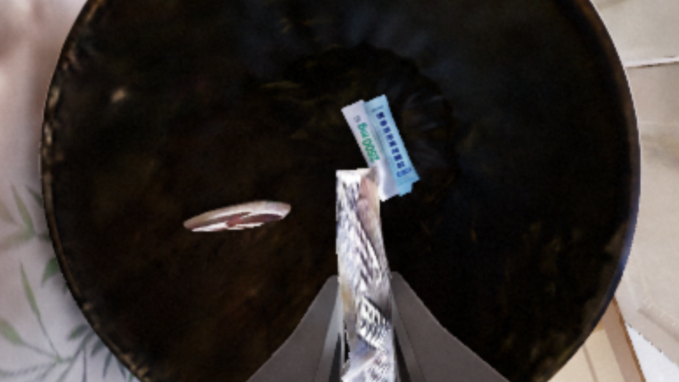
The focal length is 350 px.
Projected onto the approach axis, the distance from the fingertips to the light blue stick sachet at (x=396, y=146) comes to 243 millimeters.
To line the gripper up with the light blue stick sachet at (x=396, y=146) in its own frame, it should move 40 millimeters right and 47 millimeters down.
